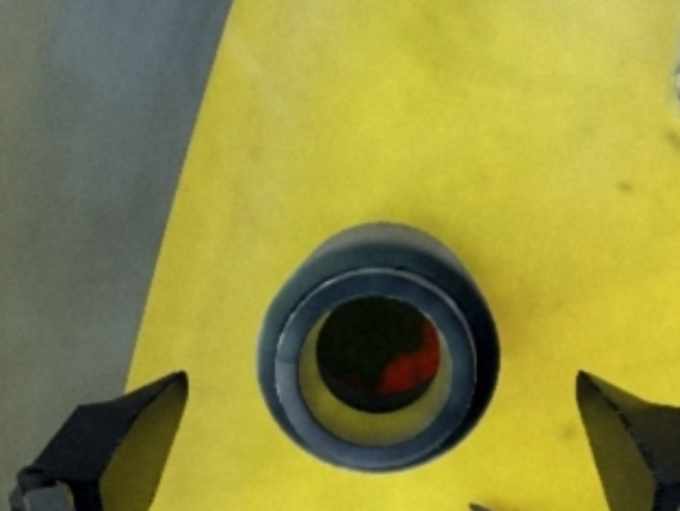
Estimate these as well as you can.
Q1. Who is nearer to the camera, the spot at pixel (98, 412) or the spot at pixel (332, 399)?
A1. the spot at pixel (98, 412)

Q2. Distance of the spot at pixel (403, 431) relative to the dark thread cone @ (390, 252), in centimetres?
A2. 3.4 cm

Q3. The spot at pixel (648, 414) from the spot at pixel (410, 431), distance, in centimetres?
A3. 4.4 cm

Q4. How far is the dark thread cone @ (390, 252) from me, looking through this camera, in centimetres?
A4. 15.6 cm

